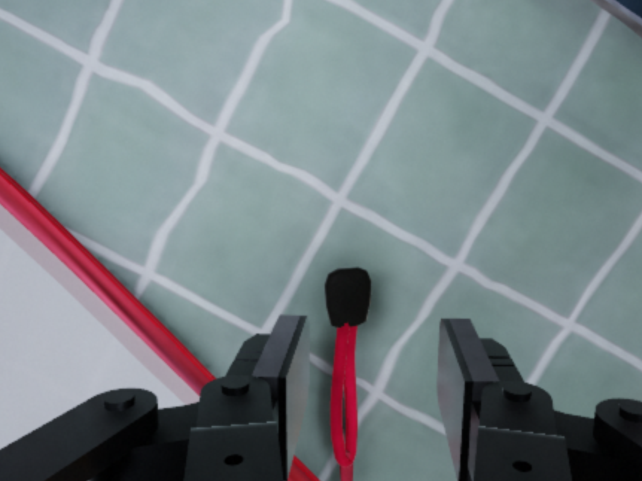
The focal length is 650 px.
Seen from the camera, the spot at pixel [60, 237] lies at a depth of 185mm.
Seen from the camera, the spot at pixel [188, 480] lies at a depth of 81mm.
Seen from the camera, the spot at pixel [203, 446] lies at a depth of 88mm.
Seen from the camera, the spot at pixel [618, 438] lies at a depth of 99mm.
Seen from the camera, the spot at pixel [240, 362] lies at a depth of 138mm.
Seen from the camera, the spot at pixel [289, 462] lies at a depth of 130mm.
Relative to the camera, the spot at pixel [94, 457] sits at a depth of 98mm.
